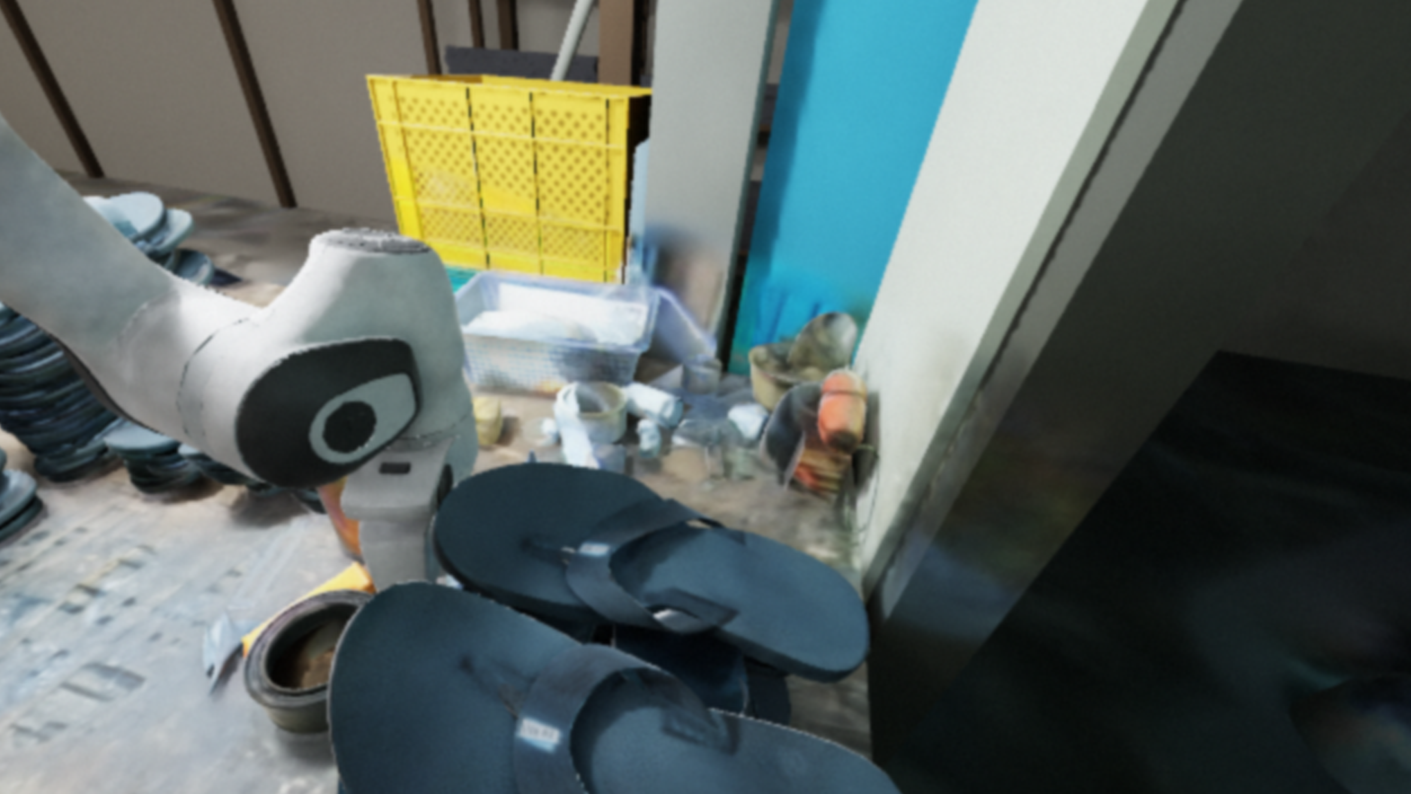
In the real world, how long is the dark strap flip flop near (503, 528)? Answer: 28.3 centimeters
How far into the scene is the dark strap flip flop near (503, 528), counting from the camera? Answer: 32.5 centimeters
